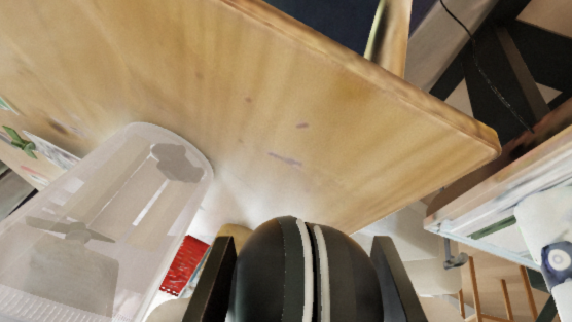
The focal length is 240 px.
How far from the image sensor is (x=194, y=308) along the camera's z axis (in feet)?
0.250

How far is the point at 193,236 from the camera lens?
1.442ft

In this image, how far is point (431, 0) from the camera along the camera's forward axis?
0.501 m

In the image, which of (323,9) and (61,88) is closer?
(61,88)

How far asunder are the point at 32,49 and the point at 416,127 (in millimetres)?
256

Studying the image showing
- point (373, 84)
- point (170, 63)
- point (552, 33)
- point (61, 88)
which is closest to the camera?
point (373, 84)

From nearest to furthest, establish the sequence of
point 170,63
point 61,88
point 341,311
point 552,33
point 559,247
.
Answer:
point 341,311, point 170,63, point 61,88, point 559,247, point 552,33

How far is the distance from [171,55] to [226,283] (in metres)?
0.125

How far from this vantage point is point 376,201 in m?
0.187

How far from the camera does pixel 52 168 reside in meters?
0.379

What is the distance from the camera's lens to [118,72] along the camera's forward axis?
0.556ft

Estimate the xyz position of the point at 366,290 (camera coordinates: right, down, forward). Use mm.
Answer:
(26, 42, 76)

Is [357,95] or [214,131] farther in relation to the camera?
[214,131]

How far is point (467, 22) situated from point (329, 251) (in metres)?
1.097

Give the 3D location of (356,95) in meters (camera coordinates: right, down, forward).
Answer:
(0.037, -0.034, 0.123)

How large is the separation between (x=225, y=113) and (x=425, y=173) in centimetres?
13.5

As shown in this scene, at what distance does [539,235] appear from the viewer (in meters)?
0.374

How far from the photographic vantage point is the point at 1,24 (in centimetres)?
17.1

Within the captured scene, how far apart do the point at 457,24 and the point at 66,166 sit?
44.45 inches

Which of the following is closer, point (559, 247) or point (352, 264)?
point (352, 264)

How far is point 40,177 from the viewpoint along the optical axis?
0.441 m

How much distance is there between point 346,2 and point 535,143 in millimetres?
478

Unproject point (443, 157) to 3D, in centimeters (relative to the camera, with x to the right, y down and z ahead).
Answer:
(9.1, -0.2, 13.5)
